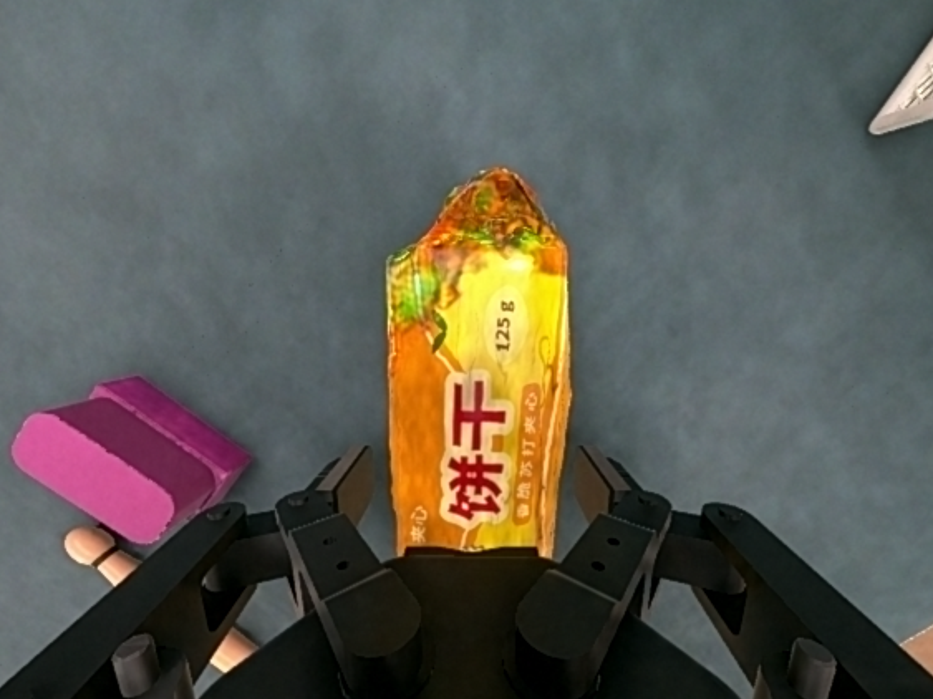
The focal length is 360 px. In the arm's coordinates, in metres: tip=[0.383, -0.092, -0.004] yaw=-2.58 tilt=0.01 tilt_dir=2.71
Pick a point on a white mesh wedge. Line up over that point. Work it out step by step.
White mesh wedge: pixel (895, 105)
Spot straight below the gripper: (473, 443)
Offset right in the picture ≈ 0.155 m
Offset up in the picture ≈ 0.134 m
Picture right, in the arm's axes = (cos(yaw), sin(yaw)) = (cos(-2.58), sin(-2.58)) = (-0.846, -0.533)
Picture up, in the arm's axes = (-sin(yaw), cos(yaw)) = (0.533, -0.846)
Move = offset right × picture right + offset up × picture up = 0.155 × (-0.846, -0.533) + 0.134 × (0.533, -0.846) = (-0.060, -0.196) m
Target = tip + move = (0.383, -0.092) + (-0.060, -0.196) = (0.323, -0.288) m
Distance to move = √((-0.060)² + (-0.196)²) = 0.205 m
Lined up before moving (within 0.02 m)? 0.205 ≥ 0.02, so no
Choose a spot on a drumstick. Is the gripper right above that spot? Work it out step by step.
Drumstick: pixel (88, 540)
Spot straight below the gripper: (473, 443)
Offset right in the picture ≈ -0.183 m
Offset up in the picture ≈ -0.043 m
Picture right, in the arm's axes = (cos(yaw), sin(yaw)) = (cos(-2.58), sin(-2.58)) = (-0.846, -0.533)
Picture up, in the arm's axes = (-sin(yaw), cos(yaw)) = (0.533, -0.846)
Move = offset right × picture right + offset up × picture up = -0.183 × (-0.846, -0.533) + (-0.043) × (0.533, -0.846) = (0.132, 0.134) m
Target = tip + move = (0.383, -0.092) + (0.132, 0.134) = (0.515, 0.042) m
Distance to move = √(0.132² + 0.134²) = 0.188 m
Lined up (within 0.02 m)? 0.188 ≥ 0.02, so no
